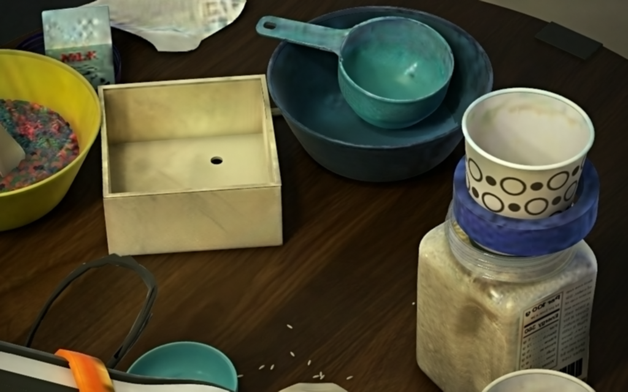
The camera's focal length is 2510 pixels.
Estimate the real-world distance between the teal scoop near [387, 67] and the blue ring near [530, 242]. 40 centimeters
